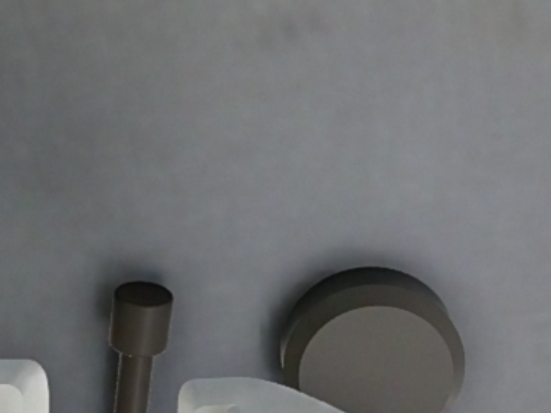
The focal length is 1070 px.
Prompt: How much distance separates the camera from the black screw seen at (138, 347)? Write numbers in words.
Response: Ninety millimetres

Prompt: How much distance separates the camera from the point at (440, 248)? Write numbers in words.
Response: Ninety-four millimetres

Prompt: How much distance separates the camera from the point at (377, 338)? Write numbers in words.
Response: Ninety millimetres

Prompt: How much distance separates the camera from the point at (533, 186)? Write numbers in words.
Response: Ninety-two millimetres

Prompt: How much distance separates the camera from the point at (429, 41)? Write numbers in words.
Response: Eighty-eight millimetres

Prompt: How much distance separates the camera from the point at (220, 403)? Write numbers in words.
Response: Sixty-three millimetres

